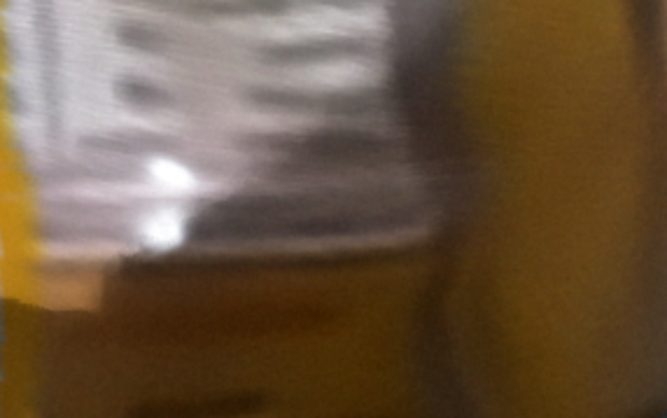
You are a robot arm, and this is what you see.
The surface at 201,122 is at a depth of 10 cm.
The camera sees the surface at 288,321 at a depth of 10 cm.
Relative to the camera, the surface at 80,152 sits at a depth of 10 cm.
The estimated depth of the surface at 542,290 from the camera is 11 cm.
Relative to the camera, the surface at 427,96 sits at a depth of 10 cm.
The Euclidean distance from the surface at 80,152 to the surface at 476,17 measures 3 cm.
The distance separating the surface at 201,122 and the surface at 427,96 is roughly 2 cm.
The picture puts the surface at 476,17 at a depth of 10 cm.
